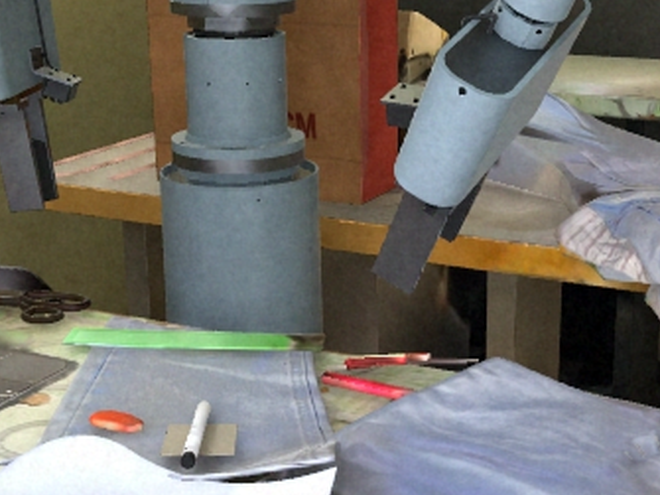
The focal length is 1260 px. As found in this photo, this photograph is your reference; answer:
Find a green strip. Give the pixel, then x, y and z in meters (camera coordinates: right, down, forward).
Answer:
(304, 344), at (-0.021, 0.078, 1.030)

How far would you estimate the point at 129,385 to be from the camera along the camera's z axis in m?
0.973

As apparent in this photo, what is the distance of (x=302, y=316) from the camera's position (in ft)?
4.255

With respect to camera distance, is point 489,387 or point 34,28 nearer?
point 489,387

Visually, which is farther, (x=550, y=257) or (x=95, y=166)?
(x=95, y=166)

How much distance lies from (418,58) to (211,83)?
524 mm

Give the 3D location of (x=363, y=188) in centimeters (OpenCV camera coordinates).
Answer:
(4.1, -7.2, 155.2)

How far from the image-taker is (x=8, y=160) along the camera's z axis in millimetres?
1089

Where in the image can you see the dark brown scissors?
(14, 296)

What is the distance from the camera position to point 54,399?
961mm

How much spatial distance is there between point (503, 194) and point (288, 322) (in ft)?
1.392

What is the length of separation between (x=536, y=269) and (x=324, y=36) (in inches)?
15.11

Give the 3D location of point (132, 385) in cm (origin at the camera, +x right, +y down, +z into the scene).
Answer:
(-14.9, 10.5, 97.3)

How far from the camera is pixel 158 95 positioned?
5.383ft

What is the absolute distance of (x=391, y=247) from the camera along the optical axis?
2.620ft

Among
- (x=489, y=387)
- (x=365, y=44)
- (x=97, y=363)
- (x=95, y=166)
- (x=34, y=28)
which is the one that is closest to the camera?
(x=489, y=387)

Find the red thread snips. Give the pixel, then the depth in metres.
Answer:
[402,357], 0.965 metres

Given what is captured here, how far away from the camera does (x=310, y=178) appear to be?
50.18 inches

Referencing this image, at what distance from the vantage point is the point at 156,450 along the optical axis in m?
0.864

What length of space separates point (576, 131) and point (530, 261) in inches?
12.50
